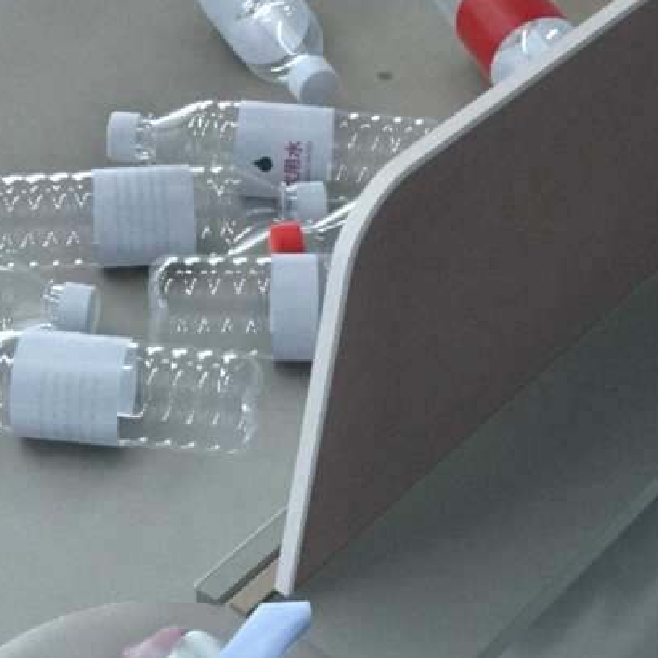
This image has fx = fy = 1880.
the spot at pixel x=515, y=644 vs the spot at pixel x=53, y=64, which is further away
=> the spot at pixel x=53, y=64
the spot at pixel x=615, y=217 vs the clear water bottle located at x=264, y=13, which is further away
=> the clear water bottle located at x=264, y=13
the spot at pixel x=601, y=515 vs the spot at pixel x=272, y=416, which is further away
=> the spot at pixel x=272, y=416
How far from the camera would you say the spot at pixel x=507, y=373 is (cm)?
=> approx. 86.1 cm
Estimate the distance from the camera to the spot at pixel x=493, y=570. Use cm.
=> approx. 80.4 cm
